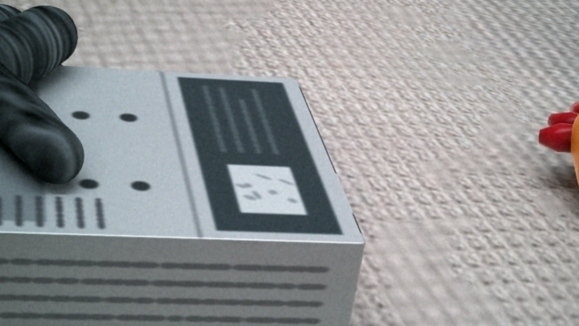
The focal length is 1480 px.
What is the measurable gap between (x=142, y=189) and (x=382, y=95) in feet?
0.71

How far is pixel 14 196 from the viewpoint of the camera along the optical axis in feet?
1.51

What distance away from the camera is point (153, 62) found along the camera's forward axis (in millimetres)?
670

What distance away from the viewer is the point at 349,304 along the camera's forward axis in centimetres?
47.6

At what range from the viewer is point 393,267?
1.758 ft

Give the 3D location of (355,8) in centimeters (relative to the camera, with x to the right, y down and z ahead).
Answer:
(3.4, -8.0, 76.3)

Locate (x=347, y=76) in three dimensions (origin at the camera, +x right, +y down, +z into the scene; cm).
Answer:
(2.7, -4.0, 68.2)

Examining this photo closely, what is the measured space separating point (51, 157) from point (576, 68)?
34.9cm

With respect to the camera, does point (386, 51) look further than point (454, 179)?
Yes

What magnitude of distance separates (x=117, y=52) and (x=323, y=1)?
13.7 centimetres

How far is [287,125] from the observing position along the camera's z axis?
1.754 ft

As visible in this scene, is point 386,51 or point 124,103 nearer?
point 124,103

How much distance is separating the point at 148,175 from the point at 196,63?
0.20m

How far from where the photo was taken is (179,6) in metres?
0.73

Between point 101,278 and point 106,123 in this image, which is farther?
point 106,123

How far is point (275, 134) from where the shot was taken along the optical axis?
1.726ft

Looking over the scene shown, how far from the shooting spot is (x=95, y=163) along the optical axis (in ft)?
1.60
